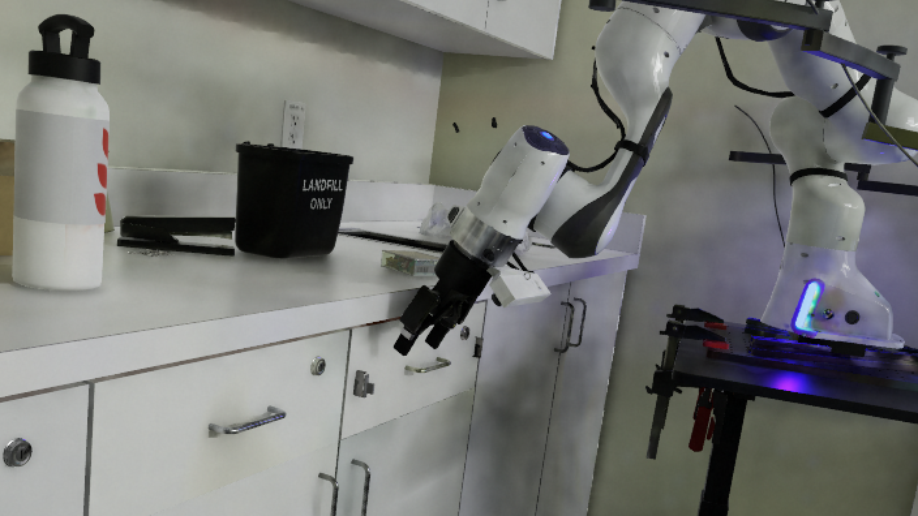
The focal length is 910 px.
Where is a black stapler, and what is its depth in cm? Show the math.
Location: (209, 227)
Opposite edges: (120, 232), (231, 236)
Span in pixels = √((231 − 120)² + (236 − 232)²) = 111 px
True span ≈ 16.0 cm
Distance from the camera = focal length × true span / span in pixels = 910 × 16.0 / 111 = 131.2 cm
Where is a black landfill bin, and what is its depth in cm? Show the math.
Location: (275, 181)
Opposite edges: (278, 257), (294, 148)
Span in pixels = √((294 − 278)² + (257 − 148)²) = 110 px
True span ≈ 16.8 cm
Distance from the camera = focal length × true span / span in pixels = 910 × 16.8 / 110 = 139.0 cm
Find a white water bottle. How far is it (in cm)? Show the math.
Location: (58, 157)
Opposite edges: (57, 290), (65, 14)
Span in pixels = √((65 − 57)² + (290 − 14)²) = 276 px
True span ≈ 28.1 cm
Distance from the camera = focal length × true span / span in pixels = 910 × 28.1 / 276 = 92.6 cm
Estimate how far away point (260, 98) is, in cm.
186.7
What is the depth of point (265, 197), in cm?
137.6
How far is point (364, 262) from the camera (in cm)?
149.2
